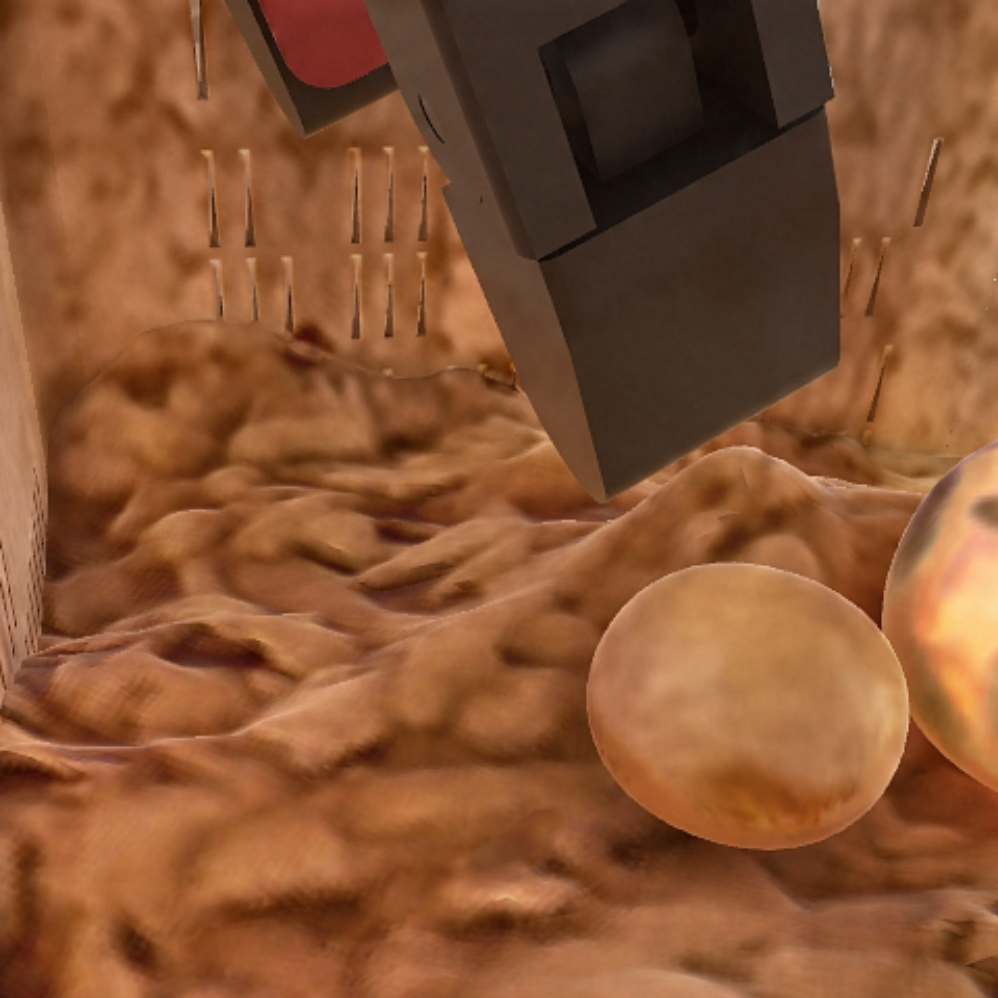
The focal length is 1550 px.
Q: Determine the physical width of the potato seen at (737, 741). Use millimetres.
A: 57
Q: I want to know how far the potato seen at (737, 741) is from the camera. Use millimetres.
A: 265
